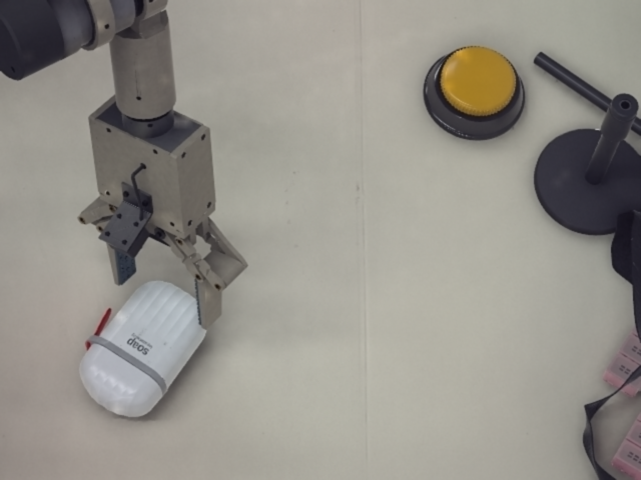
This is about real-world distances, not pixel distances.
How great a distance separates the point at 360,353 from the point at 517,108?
0.259m

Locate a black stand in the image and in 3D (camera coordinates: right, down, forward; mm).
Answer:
(591, 194), at (225, -38, 1788)

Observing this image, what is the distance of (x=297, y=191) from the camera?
1782 mm

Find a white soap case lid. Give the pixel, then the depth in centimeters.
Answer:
(110,369), 165.6 centimeters

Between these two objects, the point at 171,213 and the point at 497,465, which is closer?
the point at 171,213

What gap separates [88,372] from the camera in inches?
65.26

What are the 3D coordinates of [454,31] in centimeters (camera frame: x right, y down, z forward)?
(11.5, -18.0, 185.8)

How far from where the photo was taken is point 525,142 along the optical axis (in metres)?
1.818

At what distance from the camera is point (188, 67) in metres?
1.822

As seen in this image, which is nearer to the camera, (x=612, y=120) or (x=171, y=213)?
(x=171, y=213)

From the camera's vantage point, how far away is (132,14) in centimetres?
144.4

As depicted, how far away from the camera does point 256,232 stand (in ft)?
5.783

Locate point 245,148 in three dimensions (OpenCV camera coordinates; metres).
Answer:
(-0.062, -0.076, 1.794)

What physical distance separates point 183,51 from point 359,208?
8.10 inches

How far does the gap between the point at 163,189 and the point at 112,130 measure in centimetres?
5.6

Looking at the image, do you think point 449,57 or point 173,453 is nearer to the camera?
point 173,453

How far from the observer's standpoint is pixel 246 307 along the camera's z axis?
1734 mm

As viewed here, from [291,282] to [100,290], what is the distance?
0.507 feet

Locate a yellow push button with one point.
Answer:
(481, 87)

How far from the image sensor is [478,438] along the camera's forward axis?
1.703m
